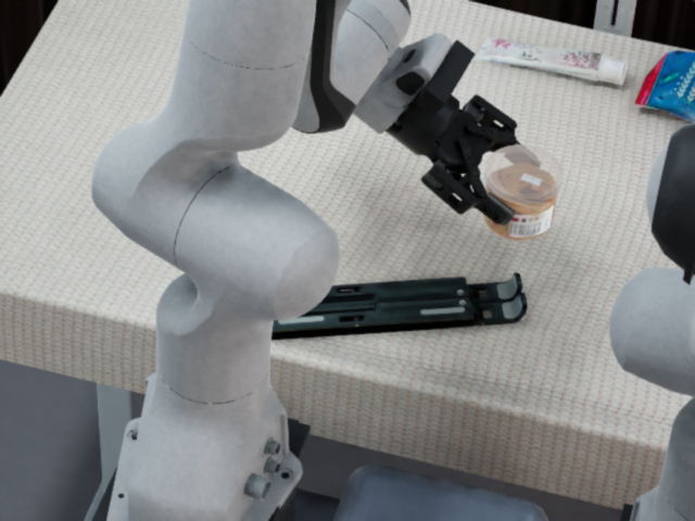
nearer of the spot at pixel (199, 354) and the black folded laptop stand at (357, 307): the spot at pixel (199, 354)
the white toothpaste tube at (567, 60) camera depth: 2.64m
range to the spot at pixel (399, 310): 2.35m
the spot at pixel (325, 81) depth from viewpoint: 2.15m
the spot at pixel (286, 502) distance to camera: 2.29m
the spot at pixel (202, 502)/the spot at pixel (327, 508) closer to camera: the spot at pixel (202, 502)
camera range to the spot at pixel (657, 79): 2.61m
